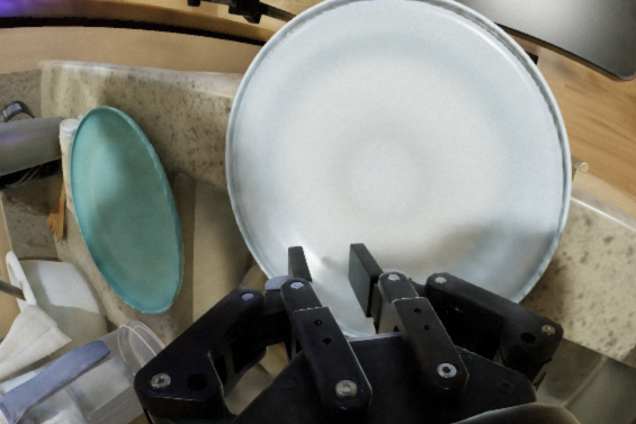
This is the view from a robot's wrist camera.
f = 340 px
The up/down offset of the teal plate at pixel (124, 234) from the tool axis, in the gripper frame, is 3 inches down.
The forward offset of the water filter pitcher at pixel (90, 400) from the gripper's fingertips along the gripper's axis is 4 inches.
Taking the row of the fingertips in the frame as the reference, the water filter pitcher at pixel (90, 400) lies below it.
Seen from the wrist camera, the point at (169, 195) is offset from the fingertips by 5 inches left.
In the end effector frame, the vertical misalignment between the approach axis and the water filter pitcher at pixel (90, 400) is 10 inches down.
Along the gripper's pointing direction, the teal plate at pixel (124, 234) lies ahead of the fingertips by 9 inches.
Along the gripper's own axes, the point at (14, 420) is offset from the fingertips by 12 inches left, 8 inches down and 0 inches forward.
